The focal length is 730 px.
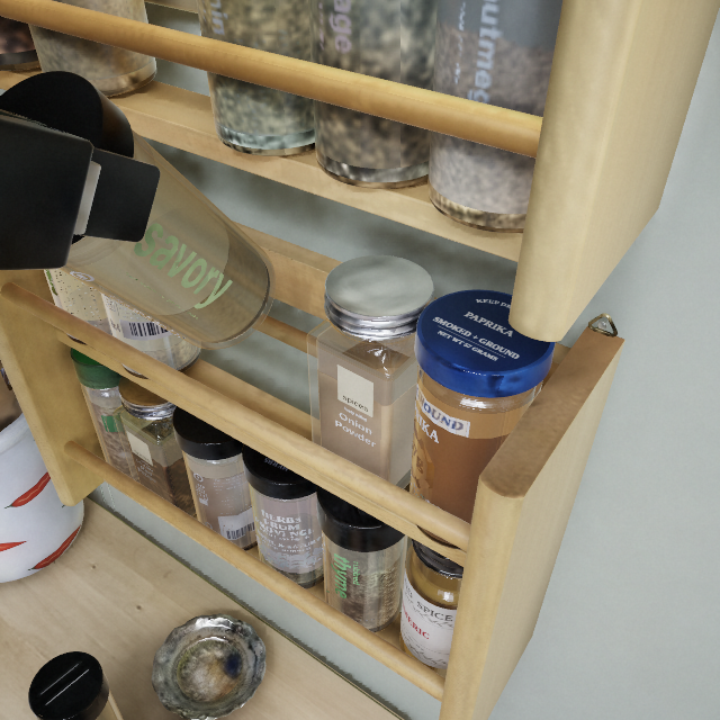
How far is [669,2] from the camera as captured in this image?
16.2cm

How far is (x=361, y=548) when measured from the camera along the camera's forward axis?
1.206ft

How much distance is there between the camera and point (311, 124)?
0.253 metres

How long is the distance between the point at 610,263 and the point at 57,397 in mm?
367

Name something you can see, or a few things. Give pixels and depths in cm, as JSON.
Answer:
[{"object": "wooden spice shelf", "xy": [512, 522], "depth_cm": 23.8}, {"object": "small dish", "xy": [200, 683], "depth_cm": 61.0}]

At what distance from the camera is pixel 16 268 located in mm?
138

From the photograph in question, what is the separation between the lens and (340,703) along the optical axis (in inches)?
23.63

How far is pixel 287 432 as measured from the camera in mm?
316

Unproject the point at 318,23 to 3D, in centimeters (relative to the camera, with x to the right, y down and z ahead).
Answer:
(-1.2, -9.9, 21.4)

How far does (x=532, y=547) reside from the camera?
0.291m

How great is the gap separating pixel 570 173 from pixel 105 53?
20.7 centimetres

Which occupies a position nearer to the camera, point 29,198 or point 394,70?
point 29,198

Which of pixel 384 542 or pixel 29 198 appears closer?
pixel 29 198

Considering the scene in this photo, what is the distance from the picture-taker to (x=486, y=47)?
18.5cm

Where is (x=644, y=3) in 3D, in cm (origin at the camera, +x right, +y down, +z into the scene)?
(5.7, -7.1, 14.5)

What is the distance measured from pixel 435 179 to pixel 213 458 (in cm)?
24.0

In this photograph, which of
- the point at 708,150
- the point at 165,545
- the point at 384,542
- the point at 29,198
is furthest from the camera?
the point at 165,545

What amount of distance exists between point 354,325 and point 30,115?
0.431ft
